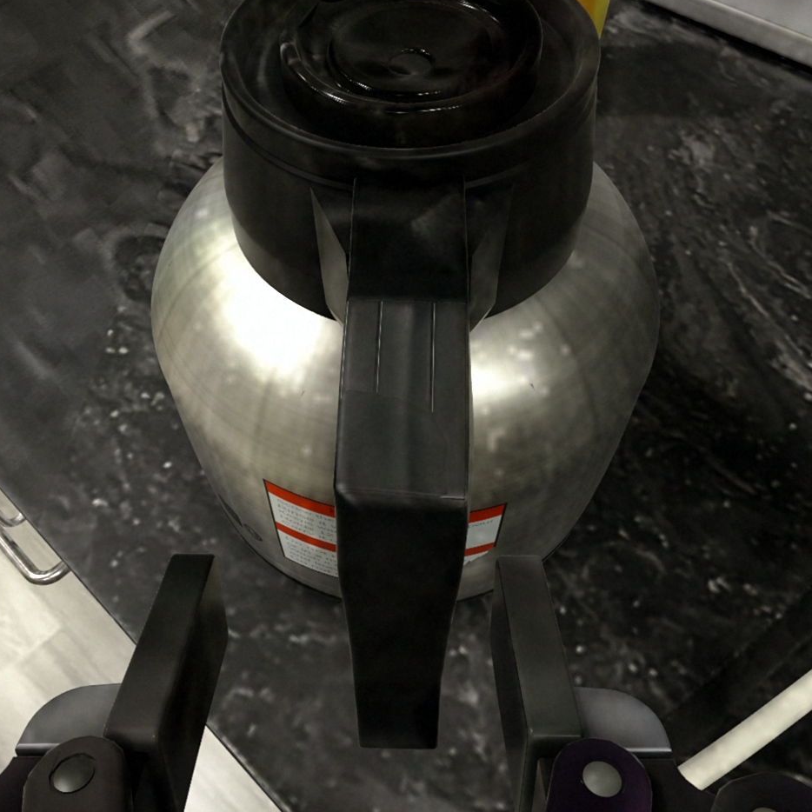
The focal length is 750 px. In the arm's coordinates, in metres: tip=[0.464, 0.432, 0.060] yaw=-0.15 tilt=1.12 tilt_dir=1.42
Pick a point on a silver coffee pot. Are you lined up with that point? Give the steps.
Silver coffee pot: pixel (337, 334)
Spot straight below the gripper: (368, 672)
Offset right in the picture ≈ -0.008 m
Offset up in the picture ≈ 0.072 m
Picture right, in the arm's axes = (cos(yaw), sin(yaw)) = (cos(-0.15), sin(-0.15)) = (0.989, -0.149)
Picture up, in the arm's axes = (-sin(yaw), cos(yaw)) = (0.149, 0.989)
Move = offset right · picture right + offset up · picture up = -0.008 · (0.989, -0.149) + 0.072 · (0.149, 0.989) = (0.003, 0.072) m
Goal = tip + move = (0.464, 0.432) + (0.003, 0.072) = (0.467, 0.504) m
Distance to move = √(0.003² + 0.072²) = 0.072 m
Lined up (within 0.02 m)? 0.072 ≥ 0.02, so no
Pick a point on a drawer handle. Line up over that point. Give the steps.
Drawer handle: pixel (55, 575)
Spot straight below the gripper: (368, 672)
Offset right in the picture ≈ -0.177 m
Offset up in the picture ≈ 0.105 m
Picture right, in the arm's axes = (cos(yaw), sin(yaw)) = (cos(-0.15), sin(-0.15)) = (0.989, -0.149)
Picture up, in the arm's axes = (-sin(yaw), cos(yaw)) = (0.149, 0.989)
Move = offset right · picture right + offset up · picture up = -0.177 · (0.989, -0.149) + 0.105 · (0.149, 0.989) = (-0.159, 0.130) m
Goal = tip + move = (0.464, 0.432) + (-0.159, 0.130) = (0.305, 0.562) m
Distance to move = √((-0.159)² + 0.130²) = 0.205 m
Lined up already (within 0.02 m)? 0.205 ≥ 0.02, so no
